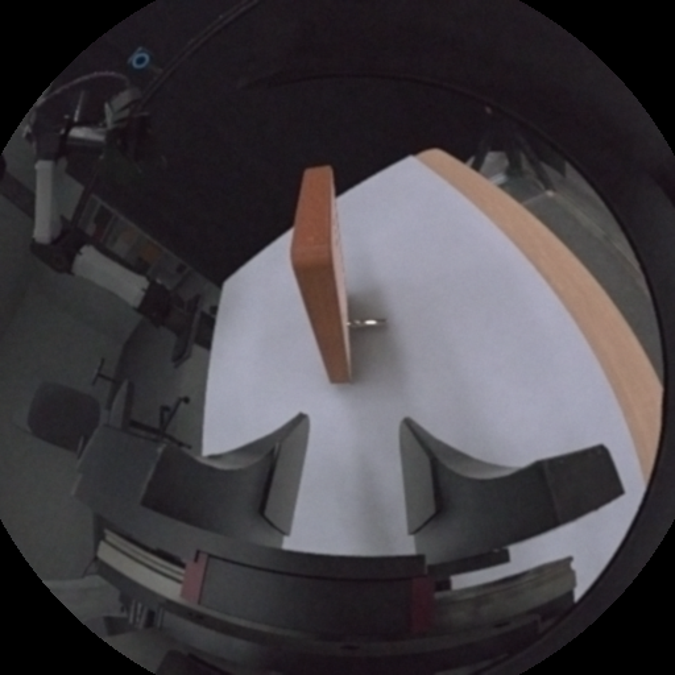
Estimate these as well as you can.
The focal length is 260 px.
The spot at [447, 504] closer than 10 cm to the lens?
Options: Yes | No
Yes
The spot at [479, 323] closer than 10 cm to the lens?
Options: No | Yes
No
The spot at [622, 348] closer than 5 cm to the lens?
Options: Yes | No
No
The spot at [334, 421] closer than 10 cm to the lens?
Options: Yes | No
No
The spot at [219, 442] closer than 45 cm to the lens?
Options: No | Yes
Yes
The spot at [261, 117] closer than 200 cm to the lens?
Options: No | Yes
Yes
